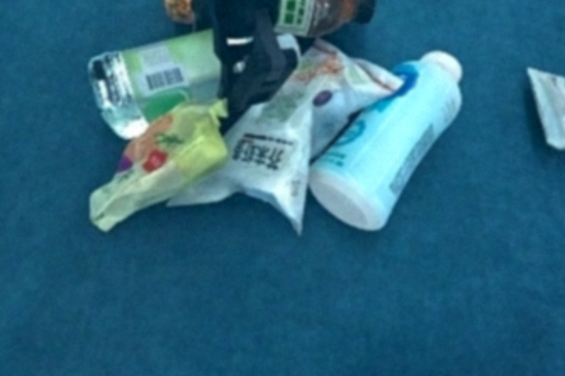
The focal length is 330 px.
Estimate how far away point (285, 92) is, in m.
0.257
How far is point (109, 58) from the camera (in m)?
0.238
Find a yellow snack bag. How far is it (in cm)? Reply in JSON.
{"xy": [175, 154], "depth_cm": 19.0}
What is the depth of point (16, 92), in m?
0.273
